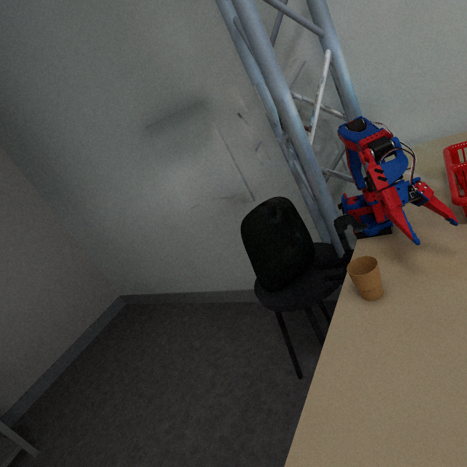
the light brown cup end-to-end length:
8.0 cm
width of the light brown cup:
4.9 cm
